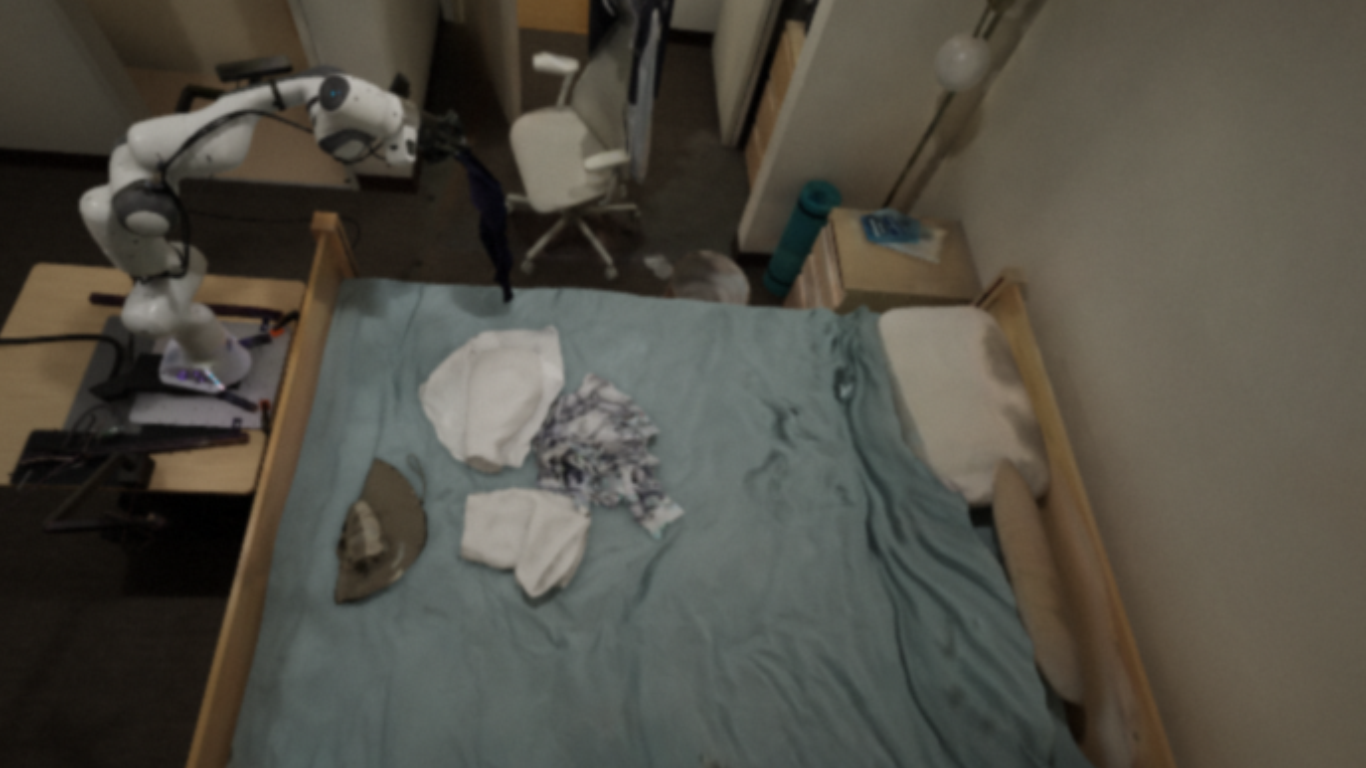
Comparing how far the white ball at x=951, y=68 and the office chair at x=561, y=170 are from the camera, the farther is the office chair.
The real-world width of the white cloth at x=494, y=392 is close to 0.4 metres.
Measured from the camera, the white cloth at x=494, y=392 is 1.9 metres away.
